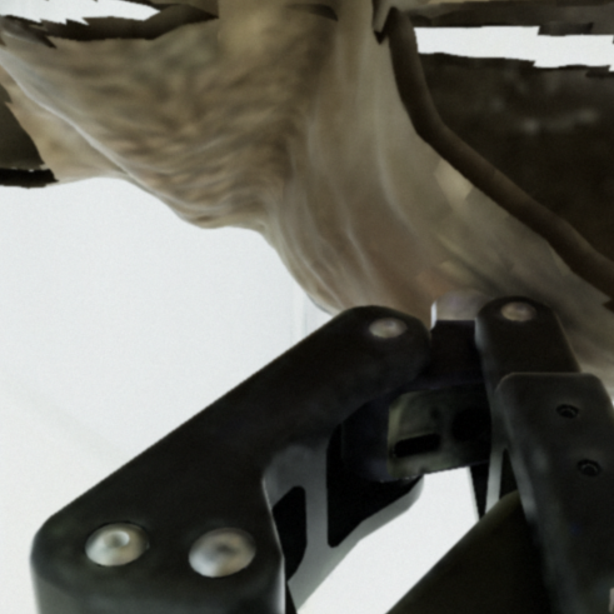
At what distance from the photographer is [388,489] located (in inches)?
5.03

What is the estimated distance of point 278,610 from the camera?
0.087m

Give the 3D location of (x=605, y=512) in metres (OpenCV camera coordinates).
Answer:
(0.027, 0.019, 0.082)

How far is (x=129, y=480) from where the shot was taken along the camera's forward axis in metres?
0.095

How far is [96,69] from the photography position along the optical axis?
0.143 metres

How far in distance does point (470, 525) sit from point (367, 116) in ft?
1.758

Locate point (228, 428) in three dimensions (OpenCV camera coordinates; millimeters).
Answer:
(-8, 13, 102)

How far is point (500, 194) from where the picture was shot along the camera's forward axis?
0.124 metres

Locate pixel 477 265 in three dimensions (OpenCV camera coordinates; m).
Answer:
(0.026, -0.006, 0.136)

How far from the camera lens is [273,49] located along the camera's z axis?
0.158 metres

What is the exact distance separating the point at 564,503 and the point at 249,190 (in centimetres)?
14.2

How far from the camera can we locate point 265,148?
19.3cm

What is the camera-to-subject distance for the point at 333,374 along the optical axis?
111mm

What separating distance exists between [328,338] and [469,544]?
37 mm

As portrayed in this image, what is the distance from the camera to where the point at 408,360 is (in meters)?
0.116
